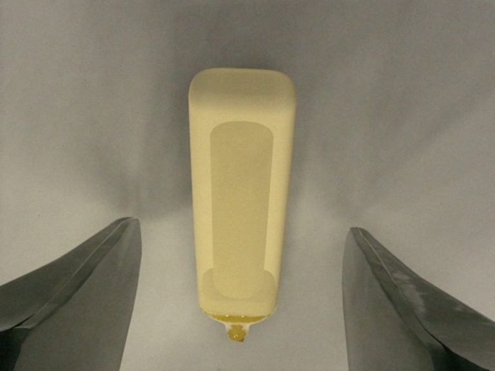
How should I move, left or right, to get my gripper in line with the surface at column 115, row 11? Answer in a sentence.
The surface at column 115, row 11 is positioned to the gripper's left.

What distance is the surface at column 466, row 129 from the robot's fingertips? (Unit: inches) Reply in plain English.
Straight-line range from the fingertips to the surface at column 466, row 129: 2.3in.

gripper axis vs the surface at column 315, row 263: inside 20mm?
no

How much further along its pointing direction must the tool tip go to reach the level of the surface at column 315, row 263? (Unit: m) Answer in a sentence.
Only counting the approach direction, the surface at column 315, row 263 is forward of the fingertip plane by 0.007m.

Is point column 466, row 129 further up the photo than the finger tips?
Yes.

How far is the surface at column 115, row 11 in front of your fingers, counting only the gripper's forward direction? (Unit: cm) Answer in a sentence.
The forward offset of the surface at column 115, row 11 from the gripper's fingertips along the gripper's axis is 1.4cm.

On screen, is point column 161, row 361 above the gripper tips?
No.

